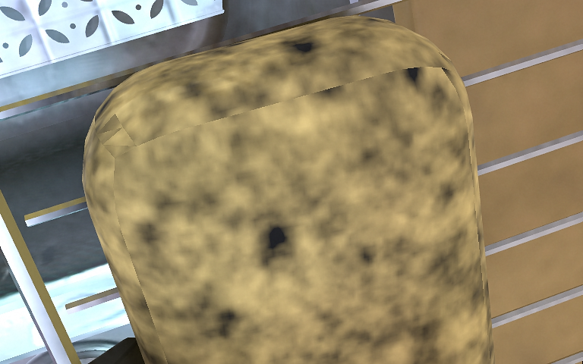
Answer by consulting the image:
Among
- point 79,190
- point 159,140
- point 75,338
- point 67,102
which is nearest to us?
point 159,140

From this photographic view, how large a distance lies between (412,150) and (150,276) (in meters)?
0.039

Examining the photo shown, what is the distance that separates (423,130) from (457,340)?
3.6 cm

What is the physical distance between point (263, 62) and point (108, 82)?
3.6 cm

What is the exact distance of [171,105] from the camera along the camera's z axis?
0.091 meters

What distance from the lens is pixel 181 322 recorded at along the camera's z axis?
0.096 meters

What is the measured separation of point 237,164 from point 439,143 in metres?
0.028

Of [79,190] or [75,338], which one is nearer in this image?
[75,338]

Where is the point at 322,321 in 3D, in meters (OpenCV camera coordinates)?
(0.004, 0.020, 0.100)

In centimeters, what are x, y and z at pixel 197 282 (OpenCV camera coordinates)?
(-1.3, 1.4, 9.3)

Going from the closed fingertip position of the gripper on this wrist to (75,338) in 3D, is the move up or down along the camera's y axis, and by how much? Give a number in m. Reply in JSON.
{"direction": "down", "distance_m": 0.036}

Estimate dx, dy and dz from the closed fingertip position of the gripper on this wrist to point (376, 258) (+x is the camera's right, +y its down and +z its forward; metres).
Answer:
(0.001, -0.020, -0.015)

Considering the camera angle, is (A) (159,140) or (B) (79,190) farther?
(B) (79,190)

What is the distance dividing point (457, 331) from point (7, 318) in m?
0.224

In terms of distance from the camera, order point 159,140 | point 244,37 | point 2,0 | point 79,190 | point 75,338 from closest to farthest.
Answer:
point 159,140, point 244,37, point 75,338, point 79,190, point 2,0

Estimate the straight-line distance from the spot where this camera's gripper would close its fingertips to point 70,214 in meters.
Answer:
0.245

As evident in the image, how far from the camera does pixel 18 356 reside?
28.7 cm

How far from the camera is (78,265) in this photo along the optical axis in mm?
290

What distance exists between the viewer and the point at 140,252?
92 mm

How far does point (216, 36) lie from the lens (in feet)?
1.381

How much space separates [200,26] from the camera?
42.2 centimetres

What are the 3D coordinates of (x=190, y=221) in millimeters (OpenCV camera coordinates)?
(-13, 5, 89)

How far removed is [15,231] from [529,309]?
4.55 inches

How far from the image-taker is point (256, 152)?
89 millimetres

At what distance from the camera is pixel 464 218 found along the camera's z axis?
10.2cm

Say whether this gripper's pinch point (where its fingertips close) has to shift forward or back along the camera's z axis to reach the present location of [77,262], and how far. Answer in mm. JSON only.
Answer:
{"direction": "forward", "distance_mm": 179}

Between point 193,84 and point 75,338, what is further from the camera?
point 75,338
